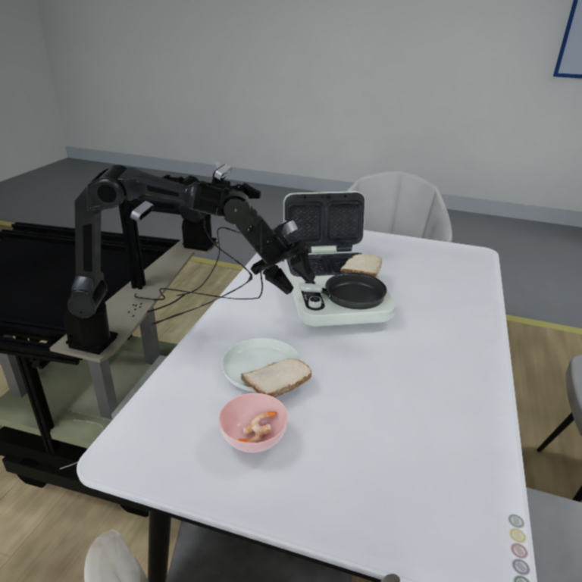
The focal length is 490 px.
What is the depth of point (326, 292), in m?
1.29
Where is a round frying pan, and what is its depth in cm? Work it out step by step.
Pixel: (362, 289)
Edges: (304, 291), (386, 291)
Size in pixels = 386 − 304 = 82 px
Real size ≈ 22.6 cm
Distance = focal length × real size ÷ size in pixels = 490 × 22.6 ÷ 82 = 135.0 cm
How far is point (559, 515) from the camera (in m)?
1.12
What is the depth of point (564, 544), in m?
1.06
